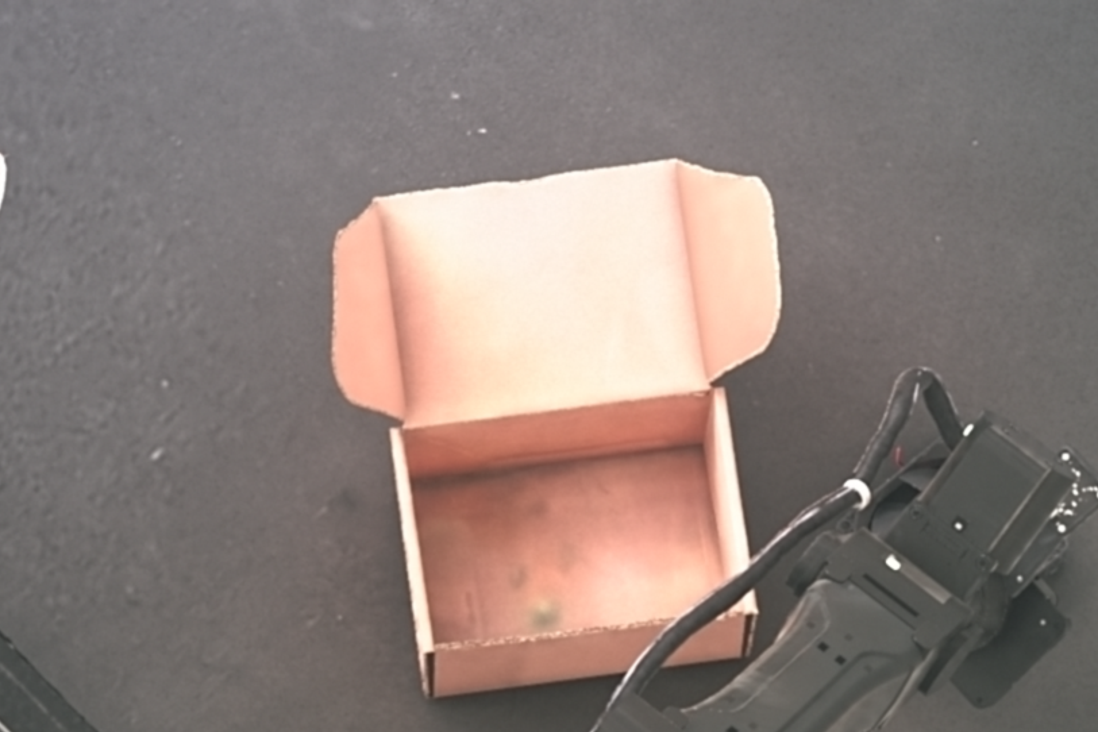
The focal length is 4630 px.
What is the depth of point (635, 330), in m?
2.422
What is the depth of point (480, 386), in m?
2.413
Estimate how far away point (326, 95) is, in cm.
255.8
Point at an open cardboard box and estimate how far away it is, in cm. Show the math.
Location: (671, 278)
Edges: (539, 179), (601, 675)
Size in the image = sqrt((601 - 539)**2 + (675 - 179)**2) = 500 px
Actual size ~ 26.2 cm
Depth = focal length * actual size / size in the image = 4630 * 26.2 / 500 = 242.6 cm
